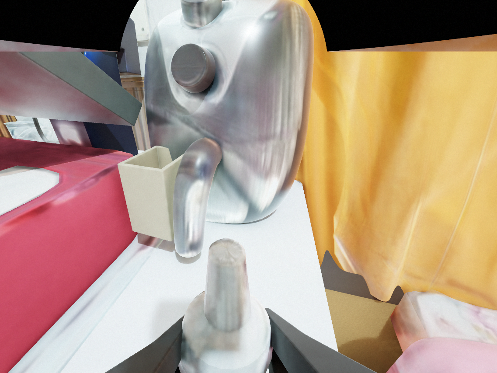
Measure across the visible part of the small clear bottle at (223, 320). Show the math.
Real span ≈ 3.4 cm
Edge pixels: (183, 320), (269, 320)
Span in the image = 269 − 183 = 86 px
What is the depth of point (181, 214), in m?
0.20
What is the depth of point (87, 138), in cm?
38.0
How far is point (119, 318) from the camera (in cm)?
19.1
